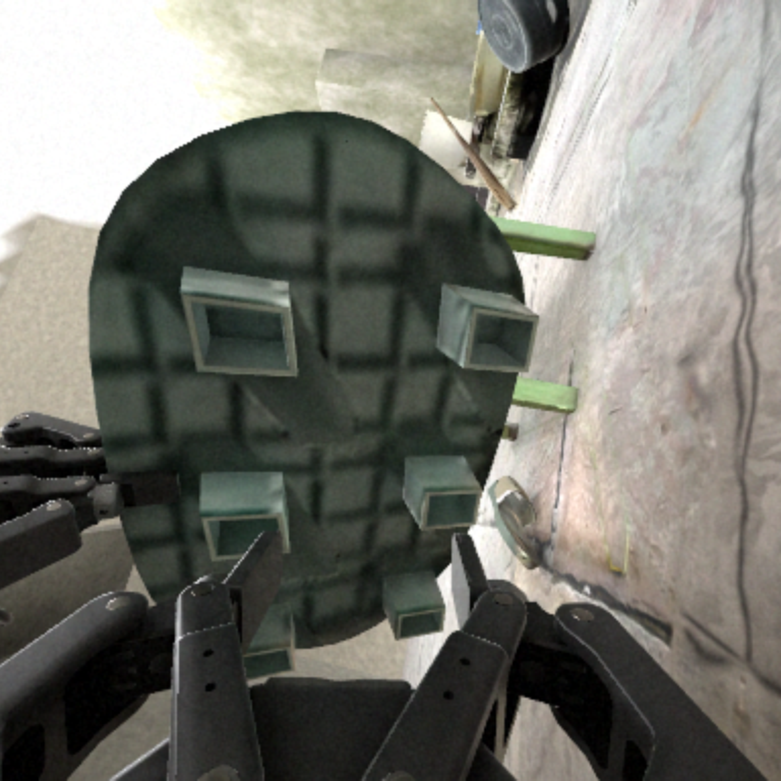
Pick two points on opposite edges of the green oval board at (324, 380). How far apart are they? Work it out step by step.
Actual size ≈ 24.5 cm
Opposite edges: (102, 437), (536, 328)
Apparent size = √((536 - 102)² + (437 - 328)²) = 447 px
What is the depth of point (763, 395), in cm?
29.0
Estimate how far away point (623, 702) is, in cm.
7.9
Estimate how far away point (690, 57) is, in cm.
49.9
